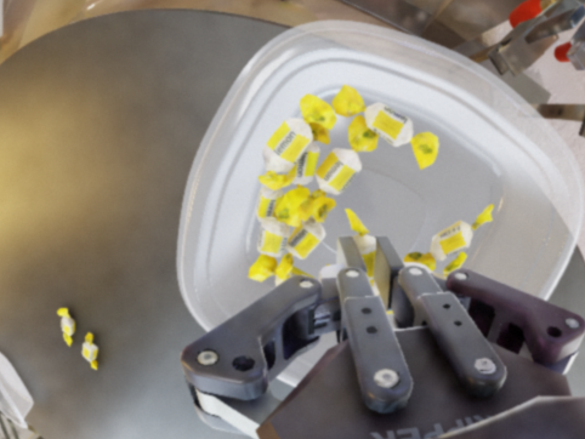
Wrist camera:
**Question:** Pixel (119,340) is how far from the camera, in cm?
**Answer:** Pixel (119,340) appears at a camera distance of 27.8 centimeters.

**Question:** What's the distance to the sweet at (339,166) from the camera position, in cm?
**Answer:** The sweet at (339,166) has a depth from the camera of 16.1 centimeters.

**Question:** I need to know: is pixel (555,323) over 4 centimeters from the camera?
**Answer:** yep

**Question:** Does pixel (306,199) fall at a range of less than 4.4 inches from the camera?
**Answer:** nope

